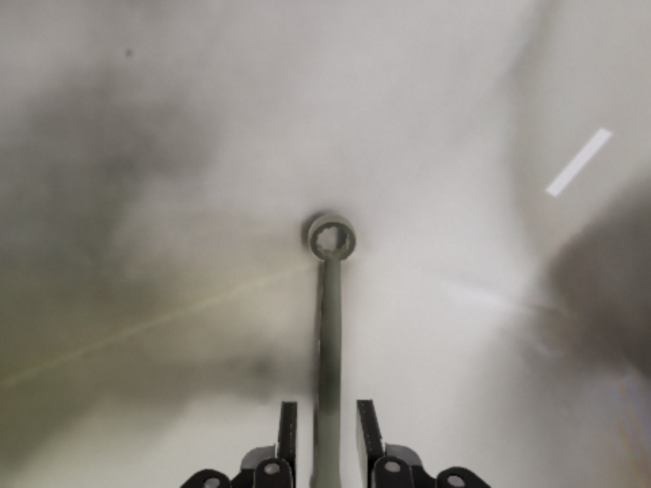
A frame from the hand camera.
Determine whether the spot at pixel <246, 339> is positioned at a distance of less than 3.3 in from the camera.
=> no
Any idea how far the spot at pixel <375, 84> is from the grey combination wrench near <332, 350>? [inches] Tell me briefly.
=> About 4.7 in, straight-line.
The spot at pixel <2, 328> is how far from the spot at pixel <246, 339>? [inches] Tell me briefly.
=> The distance is about 4.6 in.
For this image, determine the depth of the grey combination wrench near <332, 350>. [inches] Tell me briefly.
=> Close to 7.5 in.
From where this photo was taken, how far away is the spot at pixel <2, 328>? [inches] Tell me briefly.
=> The depth is 7.5 in.
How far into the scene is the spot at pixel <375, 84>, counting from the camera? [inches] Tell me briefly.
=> It's 6.9 in away.
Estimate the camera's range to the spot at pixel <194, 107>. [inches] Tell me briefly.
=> The camera is 6.9 in from the spot at pixel <194, 107>.
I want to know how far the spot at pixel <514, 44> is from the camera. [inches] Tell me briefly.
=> 6.9 in, roughly.
